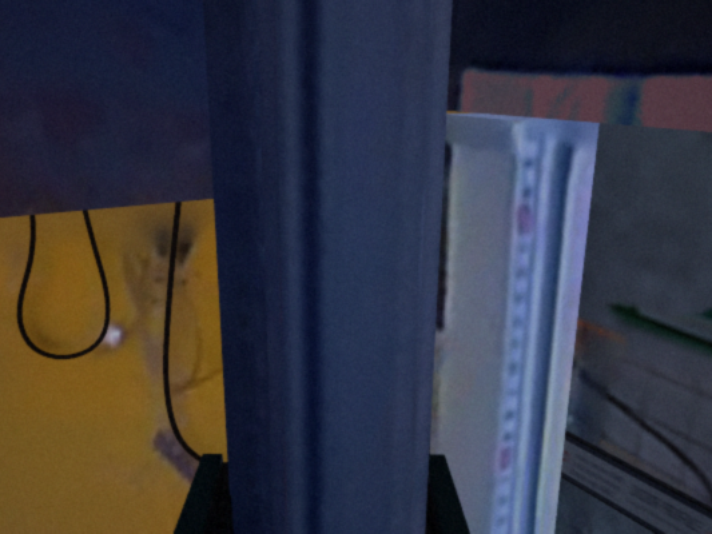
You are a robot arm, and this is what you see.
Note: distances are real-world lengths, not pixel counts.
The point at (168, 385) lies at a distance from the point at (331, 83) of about 39.7 inches.
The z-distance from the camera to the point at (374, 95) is 3.8 inches.
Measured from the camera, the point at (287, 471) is 4.5 inches away.
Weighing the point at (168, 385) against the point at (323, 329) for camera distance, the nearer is the point at (323, 329).
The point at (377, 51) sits 3.7 inches from the camera.
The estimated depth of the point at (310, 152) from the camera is 3.9 inches.
